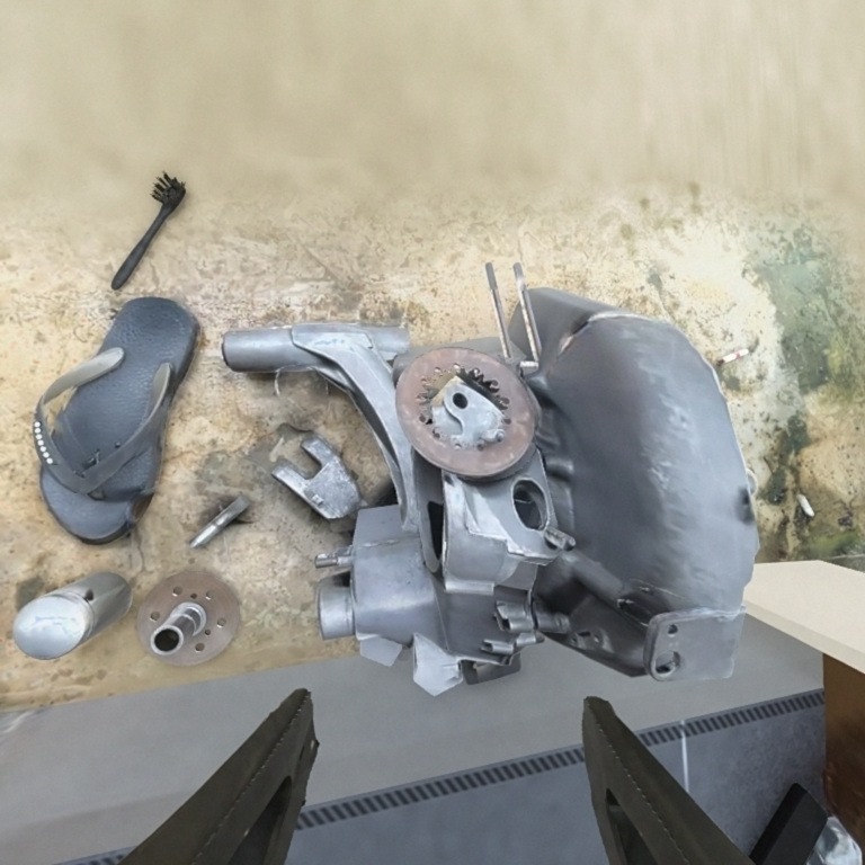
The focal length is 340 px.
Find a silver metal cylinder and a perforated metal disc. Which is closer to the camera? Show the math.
Silver metal cylinder: at (58, 626), depth ≈ 31.3 cm
Perforated metal disc: at (178, 626), depth ≈ 35.1 cm
Depths: 31.3 < 35.1
Answer: silver metal cylinder
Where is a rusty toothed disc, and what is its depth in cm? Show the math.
Location: (435, 362)
Edge pixels: (421, 455), (507, 369)
Size in the image = √((507 − 421)² + (455 − 369)²) = 122 px
Actual size ≈ 9.0 cm
Depth = focal length × actual size / size in the image = 340 × 9.0 / 122 = 25.1 cm
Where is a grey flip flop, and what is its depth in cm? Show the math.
Location: (92, 476)
Edge pixels: (70, 536), (139, 297)
Size in the image = √((139 − 70)² + (536 − 297)²) = 249 px
Actual size ≈ 26.9 cm
Depth = focal length × actual size / size in the image = 340 × 26.9 / 249 = 36.7 cm
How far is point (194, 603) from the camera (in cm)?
38.6
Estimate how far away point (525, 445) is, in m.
0.221
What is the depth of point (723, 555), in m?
0.152
